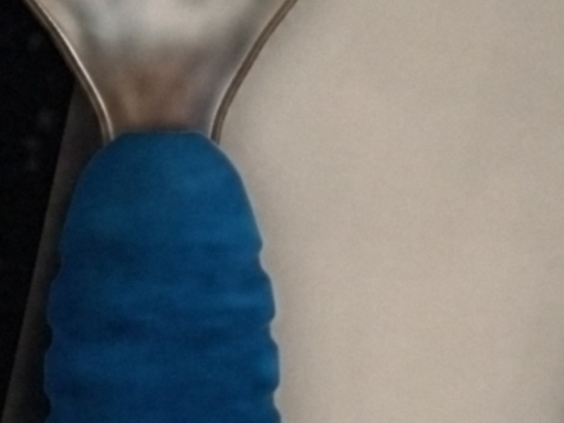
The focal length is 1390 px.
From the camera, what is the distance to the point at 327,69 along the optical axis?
0.126 meters

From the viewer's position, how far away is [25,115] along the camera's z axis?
0.116 m

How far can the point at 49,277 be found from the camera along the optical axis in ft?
0.388

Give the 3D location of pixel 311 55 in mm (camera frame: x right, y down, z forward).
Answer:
(3, -14, 125)

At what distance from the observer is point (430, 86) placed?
0.129 meters

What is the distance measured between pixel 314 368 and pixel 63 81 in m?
0.037

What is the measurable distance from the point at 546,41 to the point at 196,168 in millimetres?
40

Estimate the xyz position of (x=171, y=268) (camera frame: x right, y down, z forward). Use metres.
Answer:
(-0.009, 0.004, 0.111)

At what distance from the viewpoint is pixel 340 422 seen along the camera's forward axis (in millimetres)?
133

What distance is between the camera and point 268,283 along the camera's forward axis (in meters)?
0.115

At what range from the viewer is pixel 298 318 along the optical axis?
0.426 ft

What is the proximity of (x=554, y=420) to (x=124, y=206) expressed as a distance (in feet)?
0.174

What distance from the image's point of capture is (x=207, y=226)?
11.1 centimetres

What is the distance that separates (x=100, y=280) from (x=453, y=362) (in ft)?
0.132

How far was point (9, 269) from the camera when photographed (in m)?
0.118

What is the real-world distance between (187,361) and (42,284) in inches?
0.63

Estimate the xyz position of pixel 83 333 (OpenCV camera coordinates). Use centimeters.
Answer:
(-1.6, 1.0, 11.0)
